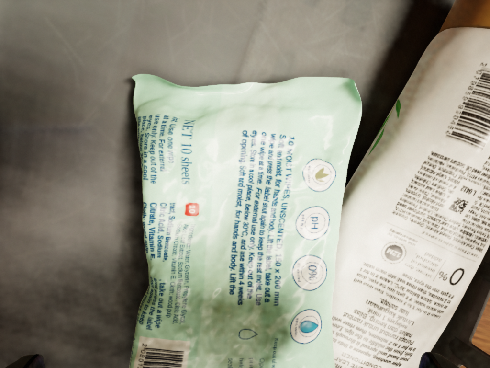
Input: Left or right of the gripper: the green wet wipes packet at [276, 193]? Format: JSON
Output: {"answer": "right"}
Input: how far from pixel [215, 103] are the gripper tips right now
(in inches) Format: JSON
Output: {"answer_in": 3.4}
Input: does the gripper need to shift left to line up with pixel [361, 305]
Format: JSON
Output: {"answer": false}
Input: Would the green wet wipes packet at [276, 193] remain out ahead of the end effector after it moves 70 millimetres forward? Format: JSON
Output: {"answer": false}
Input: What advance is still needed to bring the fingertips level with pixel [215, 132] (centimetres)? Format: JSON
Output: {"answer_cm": 5.3}
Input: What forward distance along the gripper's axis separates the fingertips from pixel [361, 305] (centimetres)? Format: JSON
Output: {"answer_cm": 5.3}
